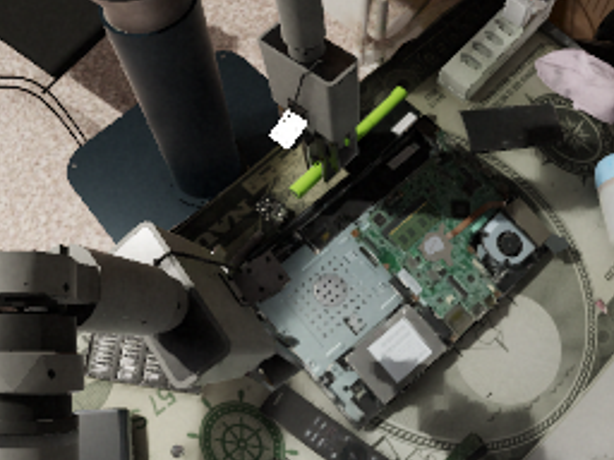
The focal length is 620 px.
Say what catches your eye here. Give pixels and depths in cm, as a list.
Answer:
- hard drive (418, 341): 69.7 cm
- black chair (46, 10): 139.0 cm
- laptop battery (392, 116): 77.1 cm
- open black laptop (324, 317): 71.4 cm

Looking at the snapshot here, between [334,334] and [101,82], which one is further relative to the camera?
[101,82]

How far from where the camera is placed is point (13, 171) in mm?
1665

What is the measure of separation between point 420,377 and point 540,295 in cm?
18.6

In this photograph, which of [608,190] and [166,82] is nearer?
[608,190]

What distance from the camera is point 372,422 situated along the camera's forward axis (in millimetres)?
685

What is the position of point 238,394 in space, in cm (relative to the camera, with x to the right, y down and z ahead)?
(-7.7, 19.0, 69.8)

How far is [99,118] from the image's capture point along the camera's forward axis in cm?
172.5

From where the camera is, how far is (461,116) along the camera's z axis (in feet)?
2.728

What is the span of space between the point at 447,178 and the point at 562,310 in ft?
0.723

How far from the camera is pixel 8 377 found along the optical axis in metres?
0.198

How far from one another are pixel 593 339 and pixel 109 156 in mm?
1109

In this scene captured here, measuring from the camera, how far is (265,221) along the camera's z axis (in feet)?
2.557

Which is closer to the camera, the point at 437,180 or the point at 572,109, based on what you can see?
the point at 437,180

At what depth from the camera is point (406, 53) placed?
874mm

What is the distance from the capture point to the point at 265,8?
186.9cm

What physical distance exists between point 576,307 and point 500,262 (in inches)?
4.81

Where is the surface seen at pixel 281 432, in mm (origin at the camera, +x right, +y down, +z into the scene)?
(-25, 230, 681)
